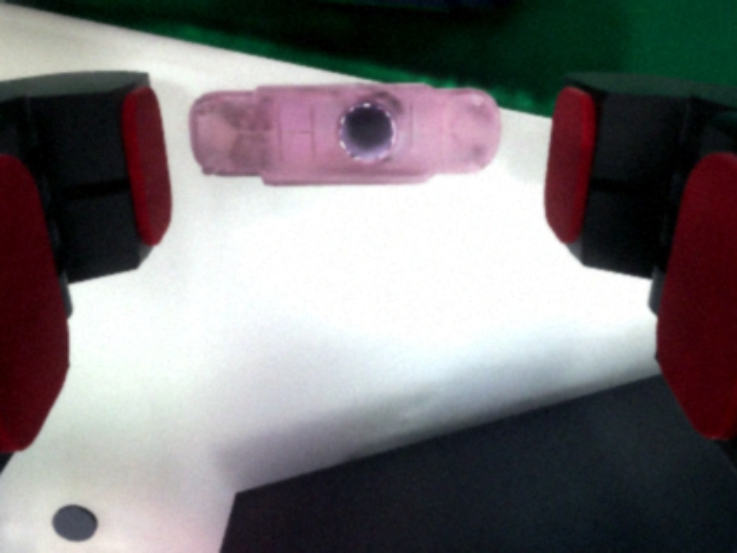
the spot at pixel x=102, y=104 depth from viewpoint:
12.1 cm.
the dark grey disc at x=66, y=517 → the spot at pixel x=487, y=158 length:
20.0 cm.
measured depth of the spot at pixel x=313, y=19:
17.8 cm.
